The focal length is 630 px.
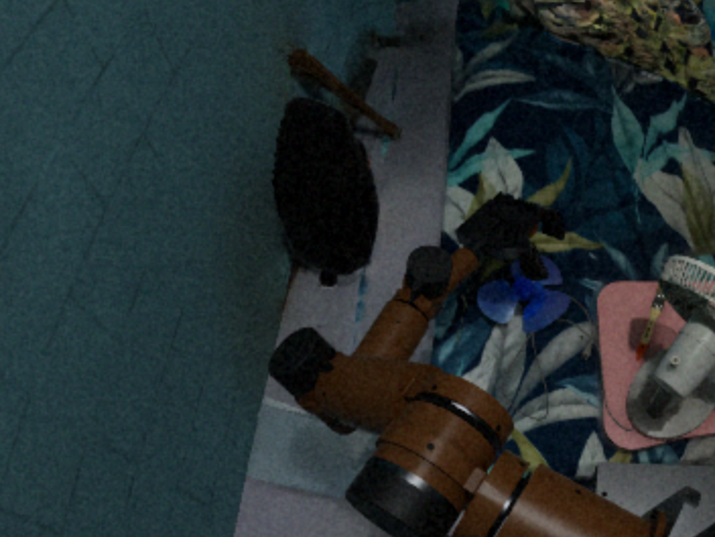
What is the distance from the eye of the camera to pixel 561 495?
1.976ft

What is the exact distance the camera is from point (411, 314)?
1.04 m

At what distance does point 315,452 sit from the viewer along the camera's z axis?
1.45m

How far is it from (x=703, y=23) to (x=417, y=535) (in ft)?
5.65

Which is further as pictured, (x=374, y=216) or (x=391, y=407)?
(x=374, y=216)

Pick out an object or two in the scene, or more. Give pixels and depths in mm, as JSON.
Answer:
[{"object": "black backpack", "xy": [336, 188], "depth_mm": 1601}]

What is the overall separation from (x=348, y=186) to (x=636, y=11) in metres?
1.04

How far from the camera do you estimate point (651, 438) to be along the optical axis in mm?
1123

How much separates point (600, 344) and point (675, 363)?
13.65 inches

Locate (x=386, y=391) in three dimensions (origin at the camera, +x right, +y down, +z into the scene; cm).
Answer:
(3.6, 15.2, 77.0)

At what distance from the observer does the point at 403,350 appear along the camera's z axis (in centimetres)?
102.0

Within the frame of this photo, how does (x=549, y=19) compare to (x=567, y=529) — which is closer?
(x=567, y=529)

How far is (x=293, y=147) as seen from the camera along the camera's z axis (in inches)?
65.73

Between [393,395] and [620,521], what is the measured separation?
0.31 m

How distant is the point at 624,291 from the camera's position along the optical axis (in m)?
1.32

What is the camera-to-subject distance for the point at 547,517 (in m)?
0.58

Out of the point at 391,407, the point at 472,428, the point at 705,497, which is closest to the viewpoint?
the point at 472,428

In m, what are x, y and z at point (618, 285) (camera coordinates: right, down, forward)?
(0.587, 0.038, 1.337)
